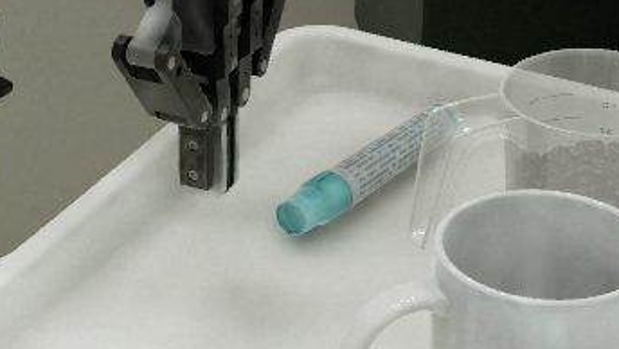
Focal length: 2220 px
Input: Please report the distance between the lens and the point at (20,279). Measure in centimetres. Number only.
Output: 93.6
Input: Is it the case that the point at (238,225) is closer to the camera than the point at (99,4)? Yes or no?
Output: Yes
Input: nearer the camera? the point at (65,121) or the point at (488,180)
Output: point at (488,180)
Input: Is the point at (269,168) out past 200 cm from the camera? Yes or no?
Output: No
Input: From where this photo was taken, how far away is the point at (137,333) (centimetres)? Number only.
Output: 94.4
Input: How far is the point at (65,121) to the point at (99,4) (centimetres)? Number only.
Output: 33.1
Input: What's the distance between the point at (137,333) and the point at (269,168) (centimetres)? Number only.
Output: 15.5
